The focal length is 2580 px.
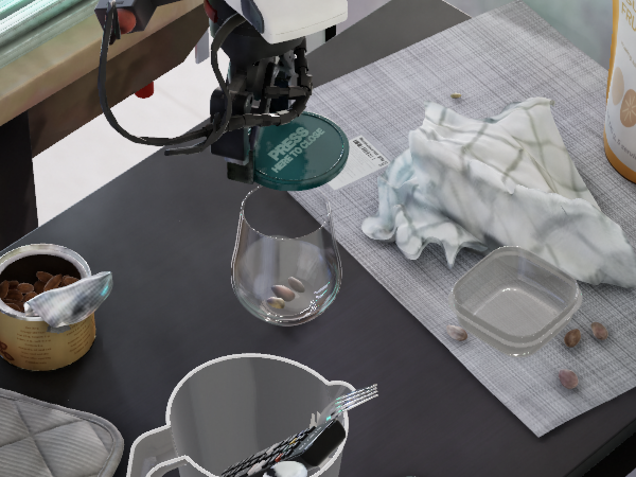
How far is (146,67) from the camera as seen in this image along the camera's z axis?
97.73 inches

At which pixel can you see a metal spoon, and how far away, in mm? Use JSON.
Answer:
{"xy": [283, 470], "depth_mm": 1815}

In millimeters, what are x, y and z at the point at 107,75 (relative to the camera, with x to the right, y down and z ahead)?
(-200, -154, 2447)

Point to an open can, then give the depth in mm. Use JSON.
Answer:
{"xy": [57, 317], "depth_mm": 2019}

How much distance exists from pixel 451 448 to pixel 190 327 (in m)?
0.246

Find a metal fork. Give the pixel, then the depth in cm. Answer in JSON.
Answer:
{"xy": [357, 393], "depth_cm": 187.7}

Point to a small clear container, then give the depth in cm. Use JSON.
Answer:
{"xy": [515, 281], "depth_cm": 213.9}

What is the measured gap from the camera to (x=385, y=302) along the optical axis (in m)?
2.127

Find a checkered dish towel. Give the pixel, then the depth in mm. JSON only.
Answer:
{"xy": [522, 170], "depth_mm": 2155}

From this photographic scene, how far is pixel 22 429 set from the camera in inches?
78.72

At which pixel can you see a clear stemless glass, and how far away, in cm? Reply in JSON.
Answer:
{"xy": [307, 279], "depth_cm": 205.1}

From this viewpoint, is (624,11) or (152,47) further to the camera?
(152,47)

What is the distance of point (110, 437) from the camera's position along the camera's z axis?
200.3cm

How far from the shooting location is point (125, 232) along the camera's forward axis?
7.179 feet

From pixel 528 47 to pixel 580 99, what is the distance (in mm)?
84

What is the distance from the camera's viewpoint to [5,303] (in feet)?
6.774

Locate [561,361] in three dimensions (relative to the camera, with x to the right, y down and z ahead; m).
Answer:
(0.195, 0.099, 2.077)

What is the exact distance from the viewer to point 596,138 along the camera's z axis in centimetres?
227.3

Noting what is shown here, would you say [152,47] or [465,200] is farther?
[152,47]

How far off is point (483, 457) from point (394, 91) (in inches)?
17.33

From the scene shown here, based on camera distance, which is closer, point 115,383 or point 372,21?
point 115,383

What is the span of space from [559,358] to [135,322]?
346 millimetres

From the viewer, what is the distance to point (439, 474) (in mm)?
1992
